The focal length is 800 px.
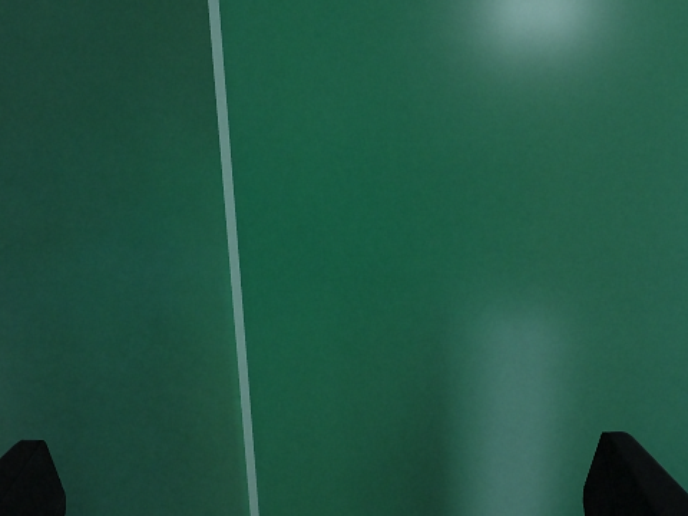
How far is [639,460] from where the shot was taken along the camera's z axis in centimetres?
9.0

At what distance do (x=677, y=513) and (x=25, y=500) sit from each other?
0.238ft

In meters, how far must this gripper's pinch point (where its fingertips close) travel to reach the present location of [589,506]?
0.035

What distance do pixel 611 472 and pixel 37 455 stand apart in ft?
0.227

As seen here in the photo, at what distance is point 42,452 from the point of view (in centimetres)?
9.9

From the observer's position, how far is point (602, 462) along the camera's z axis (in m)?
0.097

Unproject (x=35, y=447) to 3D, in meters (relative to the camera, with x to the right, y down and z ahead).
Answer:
(-0.038, 0.023, 0.097)

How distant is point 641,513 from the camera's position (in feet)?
0.278

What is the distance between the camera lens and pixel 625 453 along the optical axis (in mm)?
91

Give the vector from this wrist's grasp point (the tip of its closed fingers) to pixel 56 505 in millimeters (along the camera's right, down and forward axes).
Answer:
(-35, 6, 1)

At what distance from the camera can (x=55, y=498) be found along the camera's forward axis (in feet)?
0.341

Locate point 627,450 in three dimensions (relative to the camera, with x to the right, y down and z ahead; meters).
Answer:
(0.033, 0.022, 0.092)

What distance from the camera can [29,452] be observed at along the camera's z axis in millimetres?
96

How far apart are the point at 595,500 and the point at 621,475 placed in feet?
0.036

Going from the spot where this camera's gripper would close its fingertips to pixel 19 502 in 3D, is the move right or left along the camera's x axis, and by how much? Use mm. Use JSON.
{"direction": "left", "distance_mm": 35}

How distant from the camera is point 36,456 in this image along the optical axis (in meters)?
0.097

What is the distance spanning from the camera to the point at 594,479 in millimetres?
101

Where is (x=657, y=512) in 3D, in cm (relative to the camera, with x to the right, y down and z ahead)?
(3.2, 2.6, 8.1)

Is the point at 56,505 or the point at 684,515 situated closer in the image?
the point at 684,515

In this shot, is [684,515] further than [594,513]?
No
